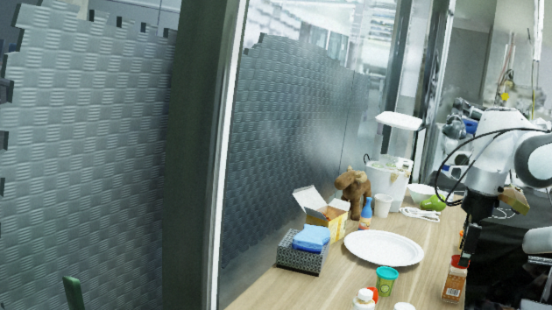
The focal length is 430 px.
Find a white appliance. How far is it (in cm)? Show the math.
Location: (385, 166)
Opposite edges: (363, 156), (412, 167)
Size in pixels = sqrt((412 - 363)**2 + (167 - 156)**2) = 50 px
Real size ~ 18.5 cm
Distance from the camera = focal length * real size / size in pixels = 430 * 18.5 / 50 = 159.1 cm
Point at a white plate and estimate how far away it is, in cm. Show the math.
Location: (366, 250)
Opposite edges: (344, 240), (424, 256)
Size in pixels = sqrt((424 - 344)**2 + (256 - 240)**2) = 82 px
Real size ~ 21.6 cm
Distance from the camera = focal length * real size / size in pixels = 430 * 21.6 / 82 = 113.3 cm
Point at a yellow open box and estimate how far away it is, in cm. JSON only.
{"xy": [310, 203], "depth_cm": 116.3}
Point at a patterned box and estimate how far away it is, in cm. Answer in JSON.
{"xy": [314, 263], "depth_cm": 94.3}
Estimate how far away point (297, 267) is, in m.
0.952
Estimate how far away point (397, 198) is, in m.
1.433
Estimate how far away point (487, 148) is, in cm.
82.1
